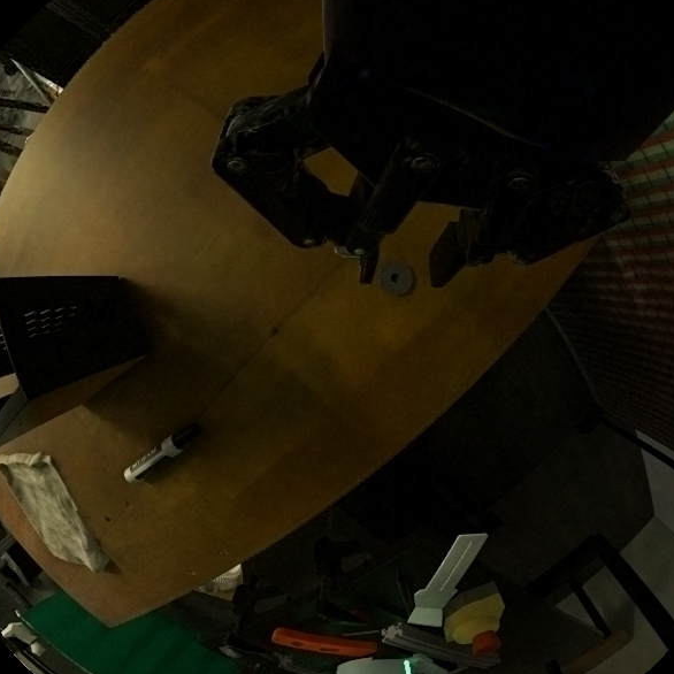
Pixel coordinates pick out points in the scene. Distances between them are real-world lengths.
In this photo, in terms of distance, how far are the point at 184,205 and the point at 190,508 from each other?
293 millimetres

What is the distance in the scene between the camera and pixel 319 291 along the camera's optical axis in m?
0.227

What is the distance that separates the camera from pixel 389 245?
220 mm

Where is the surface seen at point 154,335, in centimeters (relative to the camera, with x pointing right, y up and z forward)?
(-15.8, 0.2, 23.7)

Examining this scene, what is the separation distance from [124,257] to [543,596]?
0.837 meters

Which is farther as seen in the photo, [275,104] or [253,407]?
[253,407]

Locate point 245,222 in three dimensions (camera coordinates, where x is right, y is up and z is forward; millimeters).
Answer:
(-70, 88, 221)

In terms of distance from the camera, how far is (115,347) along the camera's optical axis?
0.640 ft

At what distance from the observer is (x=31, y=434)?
26.7 centimetres

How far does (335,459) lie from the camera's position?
247 millimetres

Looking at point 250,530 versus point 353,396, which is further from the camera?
point 250,530

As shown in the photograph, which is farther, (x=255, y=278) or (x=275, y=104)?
(x=255, y=278)

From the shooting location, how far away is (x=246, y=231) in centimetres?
22.2

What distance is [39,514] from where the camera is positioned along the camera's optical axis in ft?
0.941

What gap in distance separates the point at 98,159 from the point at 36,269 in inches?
5.82

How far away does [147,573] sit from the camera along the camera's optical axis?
0.959 feet

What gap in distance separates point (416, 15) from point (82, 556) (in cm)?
62.8
